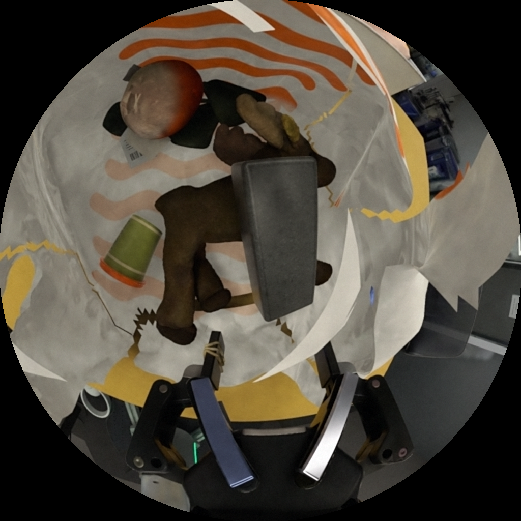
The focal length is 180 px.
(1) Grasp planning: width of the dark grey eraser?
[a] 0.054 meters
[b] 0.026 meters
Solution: [a]
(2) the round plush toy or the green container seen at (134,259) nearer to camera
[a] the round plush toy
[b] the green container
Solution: [a]
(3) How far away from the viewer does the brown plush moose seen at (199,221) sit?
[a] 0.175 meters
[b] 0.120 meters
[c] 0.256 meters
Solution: [b]
